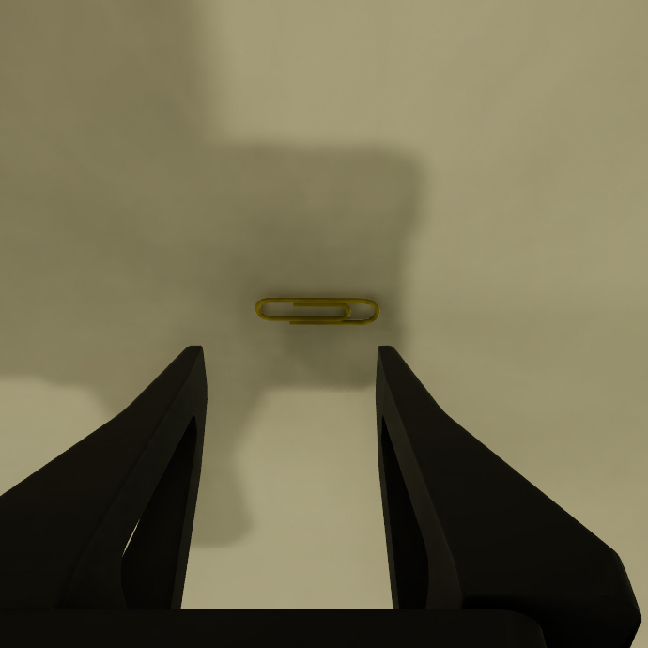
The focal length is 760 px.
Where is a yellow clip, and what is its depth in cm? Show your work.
Location: (316, 301)
Edges: (254, 310), (380, 311)
Size in pixels = sqrt((380 - 254)**2 + (311 - 310)**2) = 126 px
Real size ~ 2.9 cm
Distance = focal length * real size / size in pixels = 760 * 2.9 / 126 = 17.5 cm
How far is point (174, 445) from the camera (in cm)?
13.0
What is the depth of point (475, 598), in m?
0.081
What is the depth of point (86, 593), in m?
0.089
